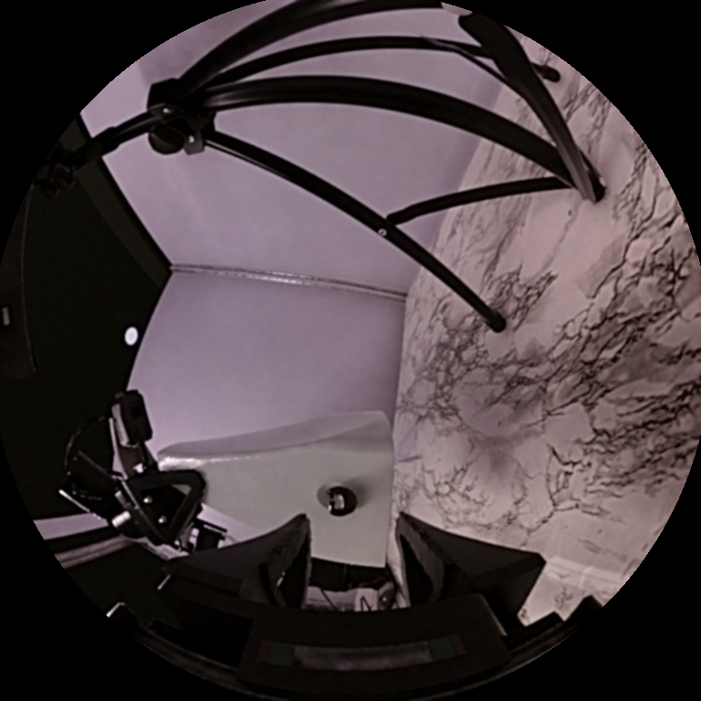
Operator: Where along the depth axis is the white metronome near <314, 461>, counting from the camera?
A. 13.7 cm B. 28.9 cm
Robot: A
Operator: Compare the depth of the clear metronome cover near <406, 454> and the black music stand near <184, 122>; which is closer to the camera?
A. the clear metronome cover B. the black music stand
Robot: B
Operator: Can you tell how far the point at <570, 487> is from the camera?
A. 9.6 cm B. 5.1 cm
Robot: A
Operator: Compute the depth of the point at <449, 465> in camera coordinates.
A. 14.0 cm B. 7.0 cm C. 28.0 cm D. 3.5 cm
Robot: C
